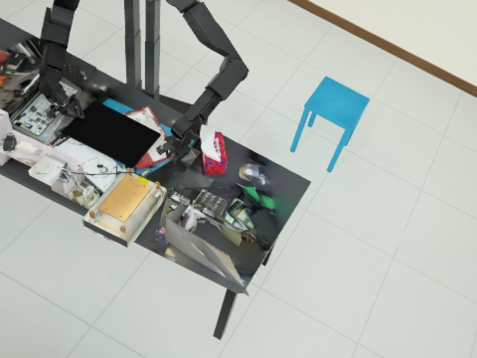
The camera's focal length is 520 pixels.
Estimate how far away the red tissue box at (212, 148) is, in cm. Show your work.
Physical size: about 21.2 cm
Edges: (209, 127), (216, 173)
Size in the image = sqrt((216 - 209)^2 + (173 - 127)^2) = 47 px
Depth = focal length * physical size / size in the image = 520 * 21.2 / 47 = 234.6 cm
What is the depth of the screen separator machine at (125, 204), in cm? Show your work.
Physical size: about 28.3 cm
Edges: (102, 237), (145, 178)
Size in the image = sqrt((145 - 102)^2 + (237 - 178)^2) = 73 px
Depth = focal length * physical size / size in the image = 520 * 28.3 / 73 = 201.6 cm
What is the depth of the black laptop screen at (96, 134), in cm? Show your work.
Physical size: about 33.6 cm
Edges: (71, 121), (141, 157)
Size in the image = sqrt((141 - 71)^2 + (157 - 121)^2) = 79 px
Depth = focal length * physical size / size in the image = 520 * 33.6 / 79 = 221.2 cm
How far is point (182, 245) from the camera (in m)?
1.99
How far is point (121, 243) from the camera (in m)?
1.97
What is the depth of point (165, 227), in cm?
205.3
